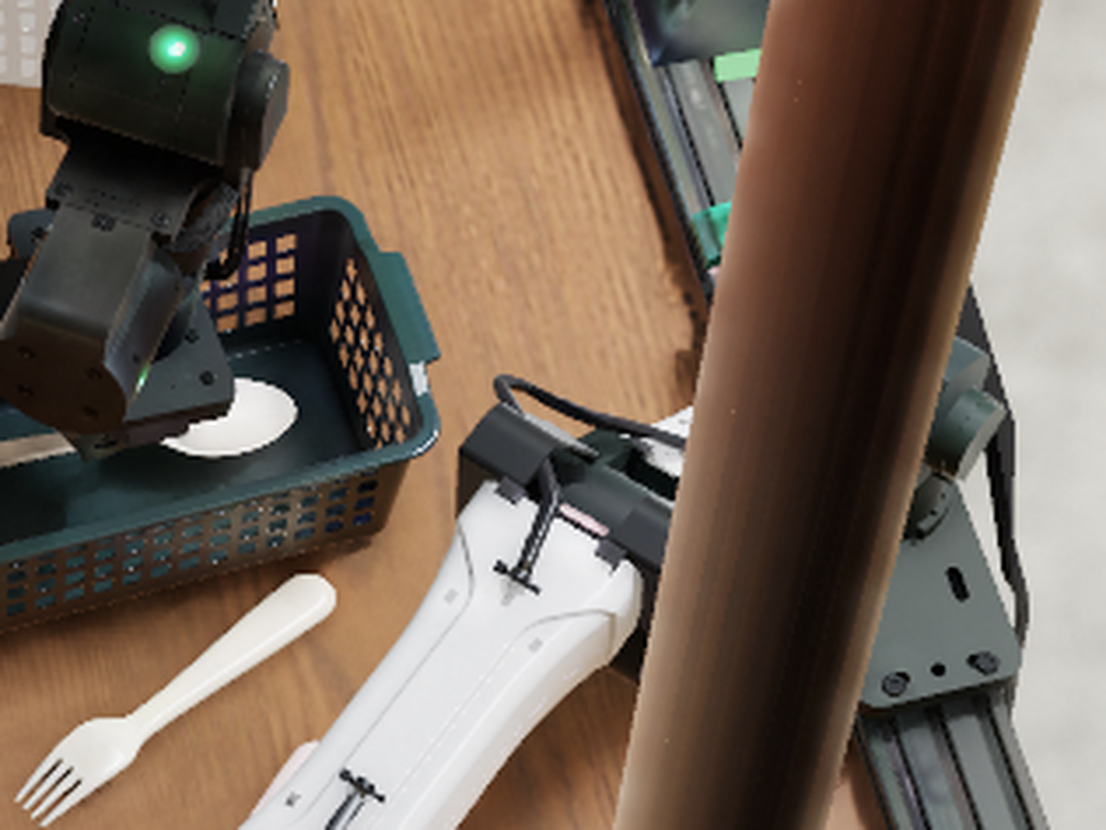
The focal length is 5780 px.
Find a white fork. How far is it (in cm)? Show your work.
Location: (250, 642)
Edge pixels: (24, 803), (328, 582)
Apparent span = √((328 - 24)² + (803 - 582)²) = 376 px
Physical span ≈ 15.7 cm
Distance from the camera = focal length · physical span / apparent span = 5780 · 15.7 / 376 = 241.3 cm
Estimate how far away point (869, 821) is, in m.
2.311
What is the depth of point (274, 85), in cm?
210.7
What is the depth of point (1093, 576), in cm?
321.0
